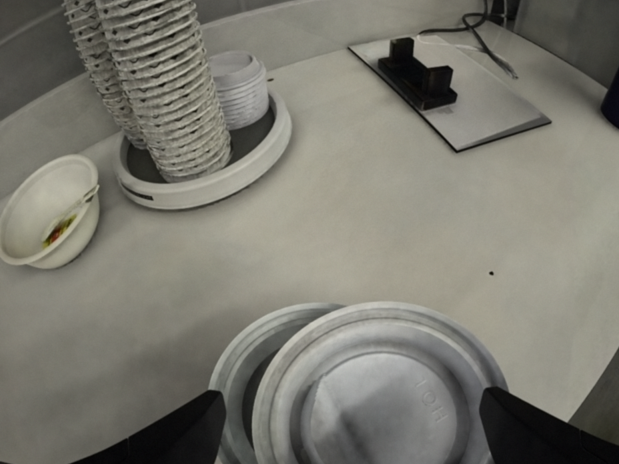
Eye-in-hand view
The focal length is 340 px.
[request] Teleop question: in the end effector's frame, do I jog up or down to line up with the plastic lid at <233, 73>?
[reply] Up
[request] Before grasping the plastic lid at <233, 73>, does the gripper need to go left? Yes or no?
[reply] Yes
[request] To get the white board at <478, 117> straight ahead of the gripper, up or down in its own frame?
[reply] Up
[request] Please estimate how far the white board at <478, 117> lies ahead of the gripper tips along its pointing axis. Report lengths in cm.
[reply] 36.0 centimetres
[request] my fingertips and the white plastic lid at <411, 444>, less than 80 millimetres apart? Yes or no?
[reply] Yes
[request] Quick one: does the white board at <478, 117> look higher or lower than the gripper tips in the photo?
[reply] Higher
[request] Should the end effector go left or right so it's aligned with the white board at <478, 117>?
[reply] Right
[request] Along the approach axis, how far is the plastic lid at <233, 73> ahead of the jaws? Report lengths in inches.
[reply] 11.0 inches
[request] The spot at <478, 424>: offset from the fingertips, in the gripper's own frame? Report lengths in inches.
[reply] Right by 1.9 inches, then down by 1.0 inches, then forward by 0.5 inches
